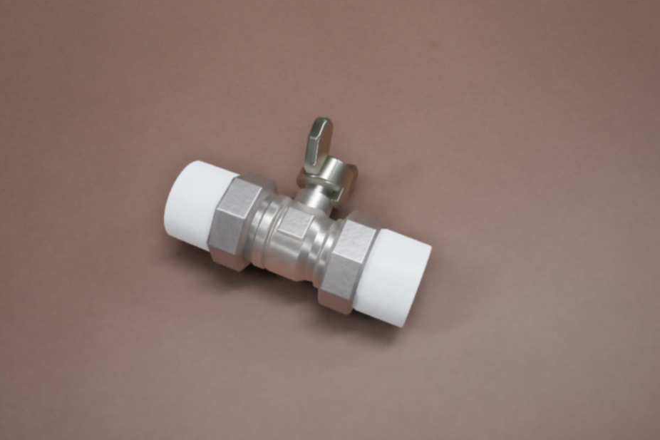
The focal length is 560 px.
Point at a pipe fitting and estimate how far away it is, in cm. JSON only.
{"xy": [373, 265], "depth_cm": 18.7}
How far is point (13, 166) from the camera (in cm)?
24.2
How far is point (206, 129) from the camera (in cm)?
25.3
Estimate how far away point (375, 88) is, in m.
0.267
